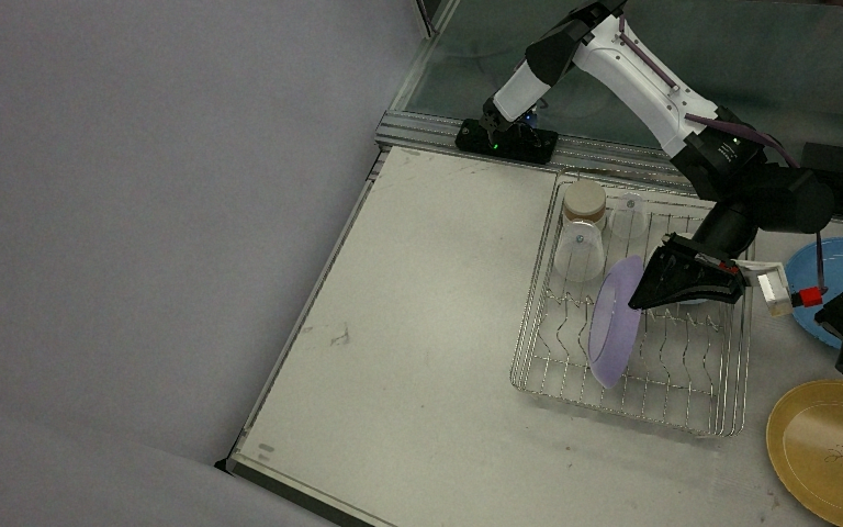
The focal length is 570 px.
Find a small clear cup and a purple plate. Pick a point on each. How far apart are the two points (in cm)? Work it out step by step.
Small clear cup: at (631, 209), depth: about 91.4 cm
Purple plate: at (613, 305), depth: about 76.6 cm
Offset in the image plane: about 16.5 cm
Depth offset = 91.4 - 76.6 = 14.8 cm
Distance = sqrt(offset in the image plane^2 + depth offset^2) = sqrt(16.5^2 + 14.8^2) = 22.2 cm
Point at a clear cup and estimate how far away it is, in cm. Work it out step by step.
Location: (579, 247)
Opposite edges: (579, 218), (579, 282)
Apparent size = 282 - 218 = 64 px
True size: about 10.9 cm
Distance from the camera = focal length * true size / apparent size = 570 * 10.9 / 64 = 97.1 cm
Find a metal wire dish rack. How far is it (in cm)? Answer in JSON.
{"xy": [565, 169], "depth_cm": 96.6}
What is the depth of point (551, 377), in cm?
91.1
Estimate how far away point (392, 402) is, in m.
0.953
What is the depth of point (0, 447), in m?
0.394
